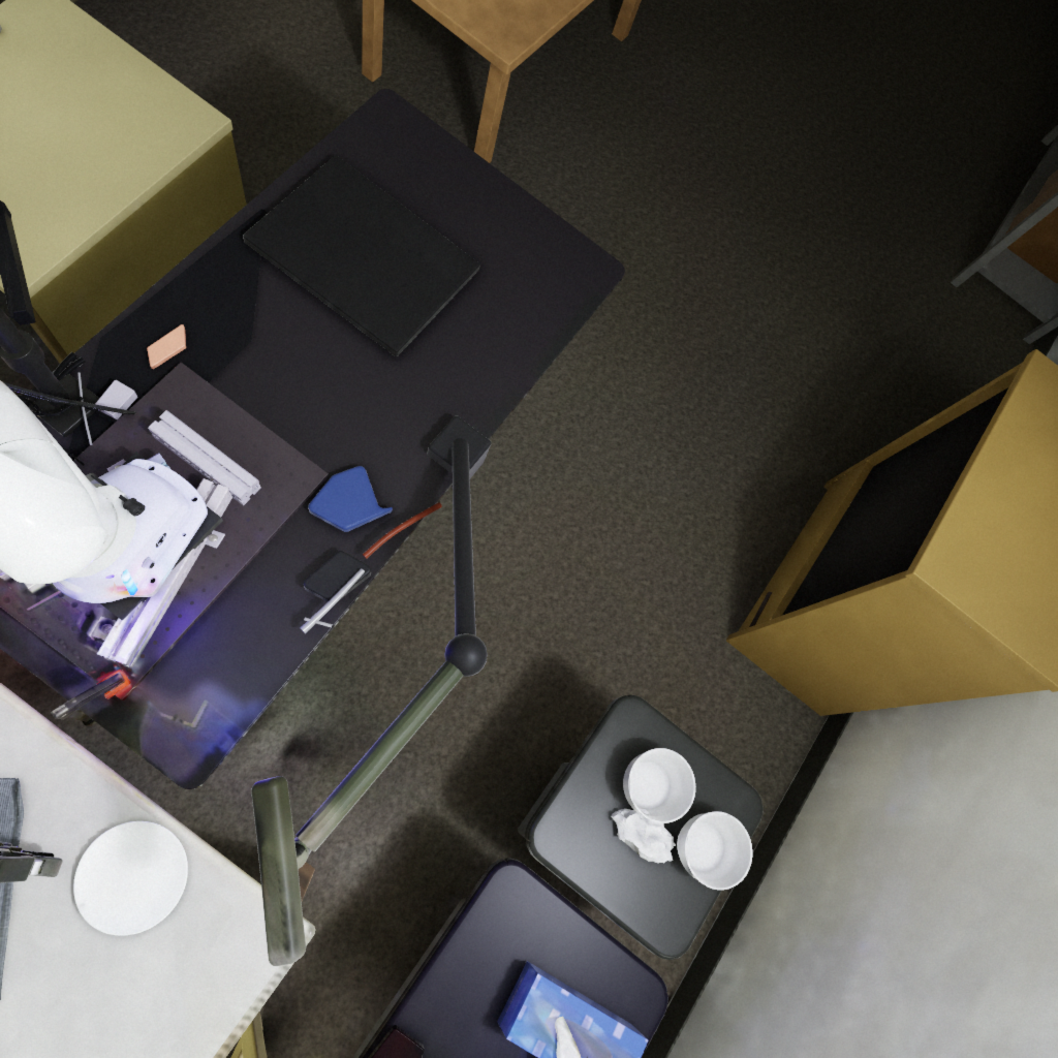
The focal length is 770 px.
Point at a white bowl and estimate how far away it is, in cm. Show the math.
Location: (650, 780)
Edge pixels: (643, 753), (677, 820)
Size in pixels = sqrt((677 - 643)**2 + (820 - 753)**2) = 75 px
Real size ~ 13.4 cm
Distance from the camera = focal length * real size / size in pixels = 770 * 13.4 / 75 = 137.6 cm
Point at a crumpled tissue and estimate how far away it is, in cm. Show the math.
Location: (648, 844)
Edge pixels: (616, 823), (671, 850)
Size in pixels = sqrt((671 - 616)**2 + (850 - 823)**2) = 61 px
Real size ~ 11.5 cm
Distance from the camera = focal length * real size / size in pixels = 770 * 11.5 / 61 = 145.2 cm
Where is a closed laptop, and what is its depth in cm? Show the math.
Location: (348, 256)
Edge pixels: (287, 196), (440, 311)
Size in pixels = sqrt((440 - 287)**2 + (311 - 196)**2) = 191 px
Real size ~ 34.4 cm
Distance from the camera = focal length * real size / size in pixels = 770 * 34.4 / 191 = 138.7 cm
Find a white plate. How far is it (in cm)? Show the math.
Location: (122, 881)
Edge pixels: (94, 842), (167, 915)
Size in pixels = sqrt((167 - 94)**2 + (915 - 842)**2) = 103 px
Real size ~ 13.9 cm
Distance from the camera = focal length * real size / size in pixels = 770 * 13.9 / 103 = 103.9 cm
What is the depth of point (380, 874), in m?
1.785
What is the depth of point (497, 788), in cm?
189.3
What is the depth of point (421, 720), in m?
0.960
